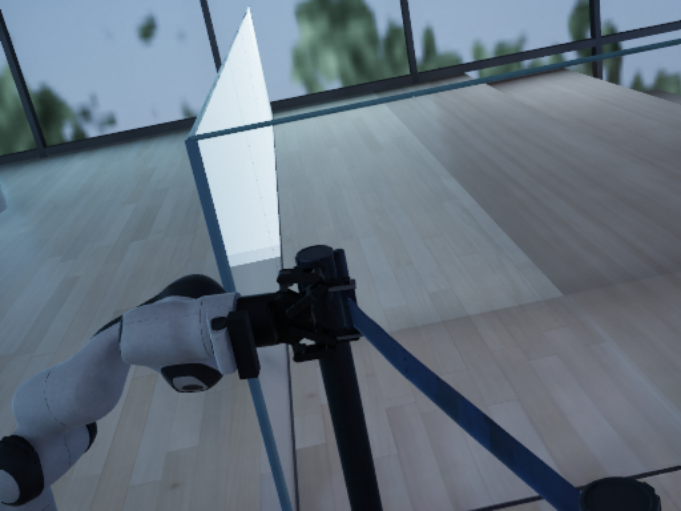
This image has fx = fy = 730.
How much further from the lens than the spot at (302,306) is the spot at (75,506) in meters? Leave out the unit.

1.17

In the actual world, the spot at (224,426) is how far from the spot at (178,333) in meters? Leave out the unit.

1.50

Say the depth of the spot at (103,477). I need it in meters. Leave out the unit.

2.27

In this photo, does the spot at (334,366) lie less than 0.68 metres from the point the shot was taken from? Yes or no?

No.

Find the distance between the spot at (224,426) and the camera. I need it in meters. Leave out the unit.

2.41

How far apart are the spot at (302,306) and the spot at (75,506) in real space, point to point in meters? Leave out the unit.

1.54

What's the depth of the spot at (178,333) in this frame in meters? Leave out the unit.

0.99

What's the depth of the spot at (319,257) in this frame in meters? Leave out the unit.

1.20

